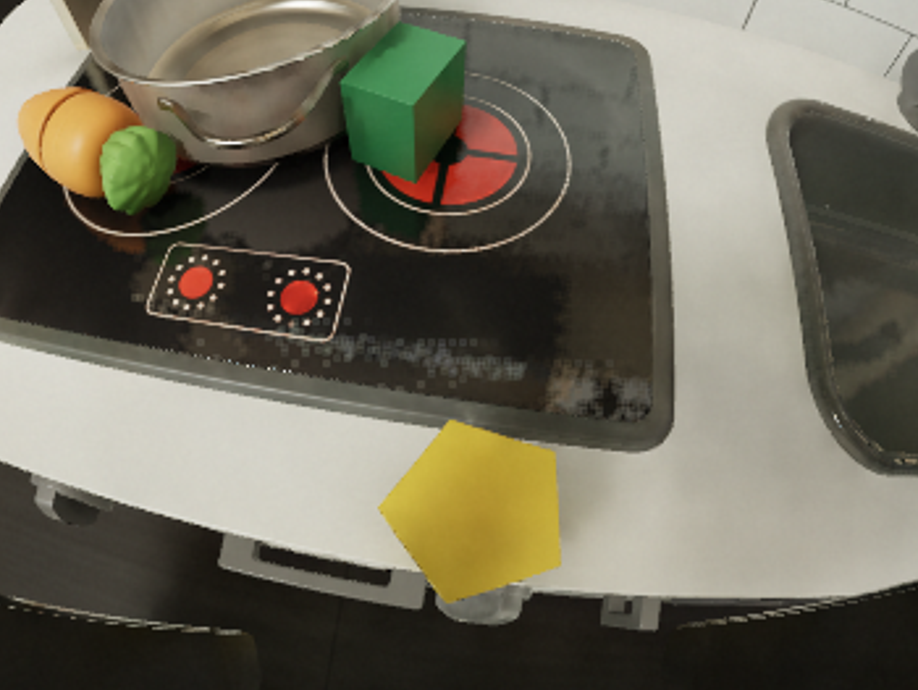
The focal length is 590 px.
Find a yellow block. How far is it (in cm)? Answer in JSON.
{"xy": [483, 478], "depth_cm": 12.3}
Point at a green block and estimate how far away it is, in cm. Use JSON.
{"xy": [415, 103], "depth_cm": 17.0}
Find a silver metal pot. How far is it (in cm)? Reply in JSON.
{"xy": [260, 17], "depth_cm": 24.8}
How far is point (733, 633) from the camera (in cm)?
6.9
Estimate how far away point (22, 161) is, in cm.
21.6
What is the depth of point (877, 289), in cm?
25.9
